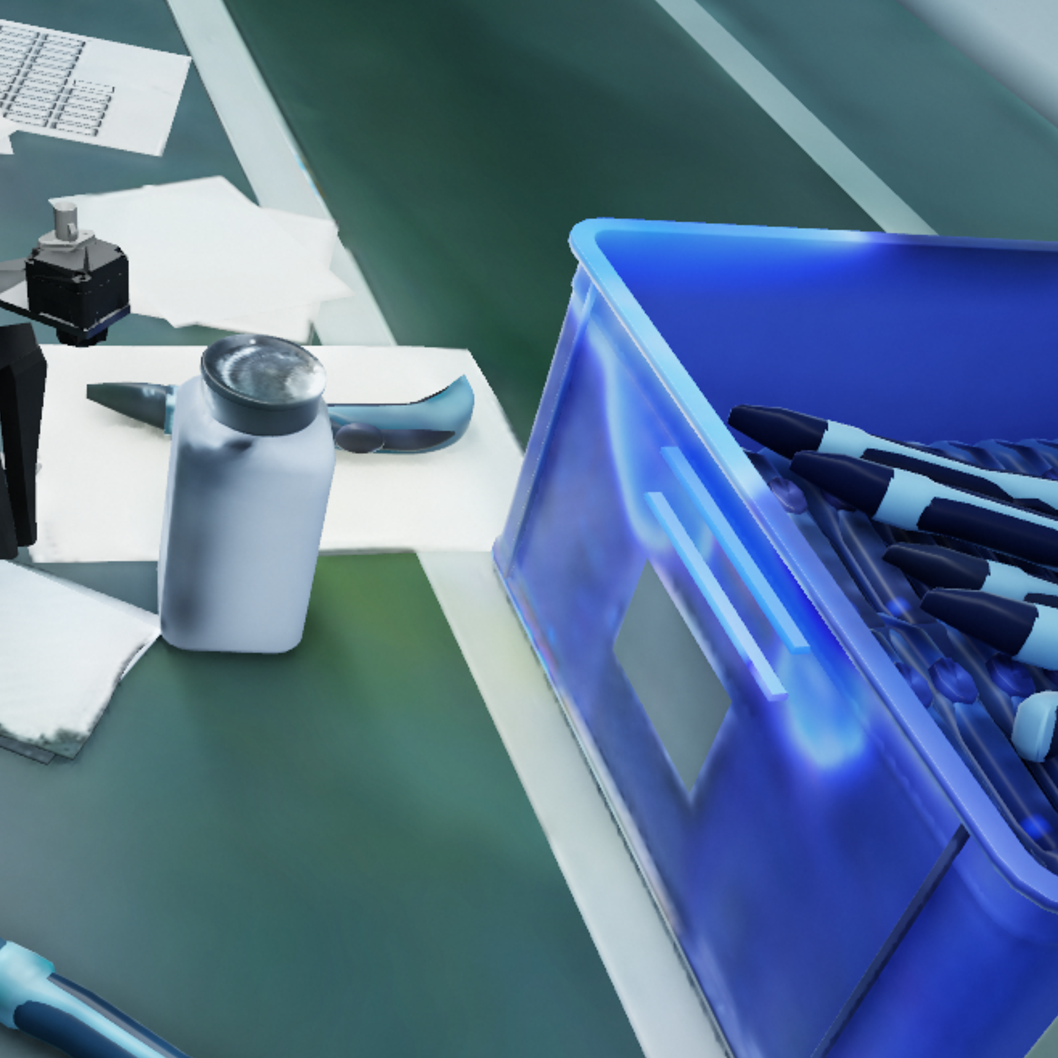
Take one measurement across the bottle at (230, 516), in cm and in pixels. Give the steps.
Real size ≈ 6.6 cm
Edges: (164, 509), (323, 526)
Size in pixels = √((323 - 164)² + (526 - 509)²) = 160 px
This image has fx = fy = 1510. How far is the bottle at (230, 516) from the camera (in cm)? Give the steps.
Distance from the camera = focal length · real size / size in pixels = 1510 · 6.6 / 160 = 62.3 cm
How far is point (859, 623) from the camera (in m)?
0.458
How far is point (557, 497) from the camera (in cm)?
65.4
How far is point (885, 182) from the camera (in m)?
1.213
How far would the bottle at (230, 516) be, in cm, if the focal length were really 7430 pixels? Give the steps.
Distance from the camera = focal length · real size / size in pixels = 7430 · 6.6 / 160 = 306.5 cm
